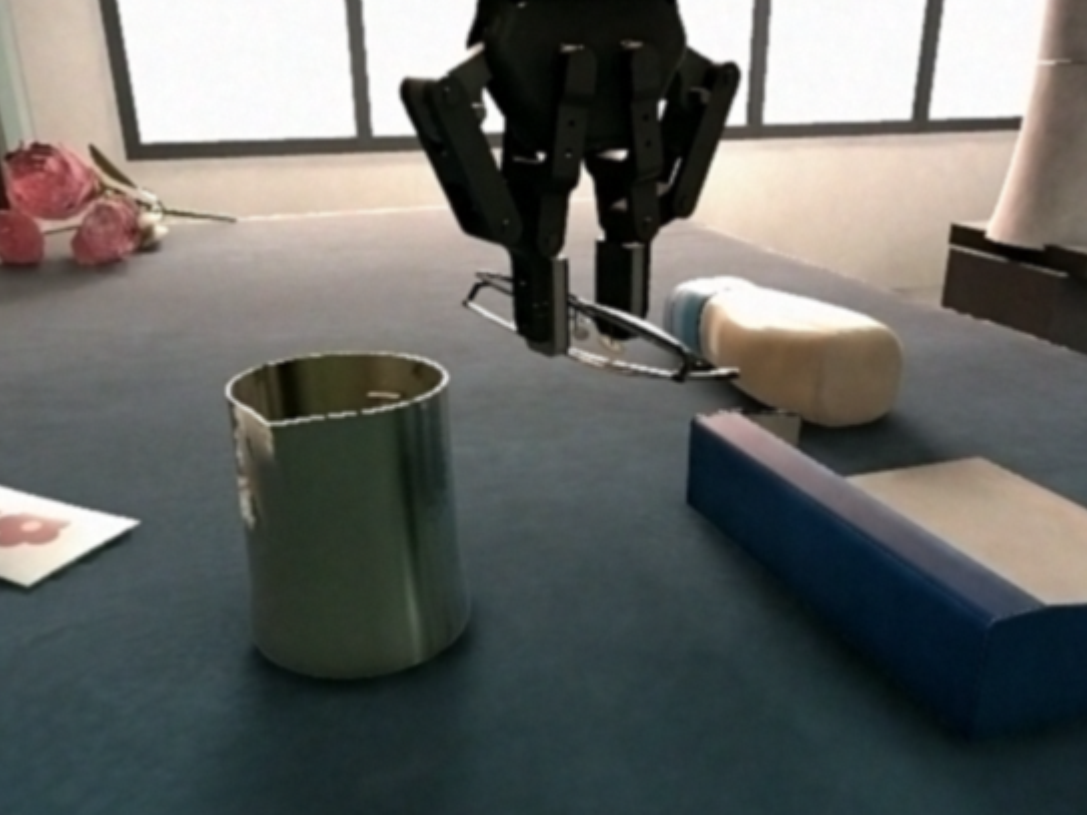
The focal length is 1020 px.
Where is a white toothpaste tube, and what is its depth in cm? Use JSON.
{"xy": [33, 537], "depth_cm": 36.3}
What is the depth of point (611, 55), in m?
0.353
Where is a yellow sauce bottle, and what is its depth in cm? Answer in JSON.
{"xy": [751, 337], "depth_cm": 49.1}
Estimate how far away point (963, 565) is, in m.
0.271
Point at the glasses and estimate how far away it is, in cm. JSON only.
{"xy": [623, 317], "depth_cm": 35.5}
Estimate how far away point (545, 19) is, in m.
0.335
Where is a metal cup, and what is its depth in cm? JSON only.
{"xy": [327, 483], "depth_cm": 26.4}
